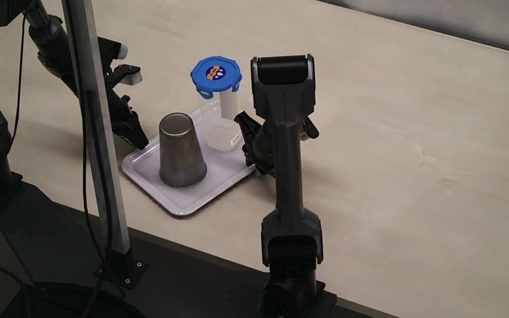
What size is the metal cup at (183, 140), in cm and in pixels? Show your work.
Real span ≈ 14.3 cm
Edges: (183, 113), (183, 188)
Span in pixels = 188 - 113 = 75 px
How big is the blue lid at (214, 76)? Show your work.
Real span ≈ 8.7 cm
Edges: (193, 82), (239, 69)
Span in pixels = √((239 - 193)² + (82 - 69)²) = 48 px
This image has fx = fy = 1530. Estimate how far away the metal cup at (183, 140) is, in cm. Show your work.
Depth = focal length × real span / span in pixels = 1530 × 14.3 / 75 = 291.7 cm
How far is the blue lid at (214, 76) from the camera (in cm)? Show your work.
Depth = focal length × real span / span in pixels = 1530 × 8.7 / 48 = 277.3 cm
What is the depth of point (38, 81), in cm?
299.9
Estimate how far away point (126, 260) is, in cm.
255.4
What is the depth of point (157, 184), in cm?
278.4
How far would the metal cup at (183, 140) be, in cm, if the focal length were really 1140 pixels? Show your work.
Depth = focal length × real span / span in pixels = 1140 × 14.3 / 75 = 217.4 cm
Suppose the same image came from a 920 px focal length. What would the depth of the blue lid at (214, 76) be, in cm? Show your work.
Depth = focal length × real span / span in pixels = 920 × 8.7 / 48 = 166.7 cm
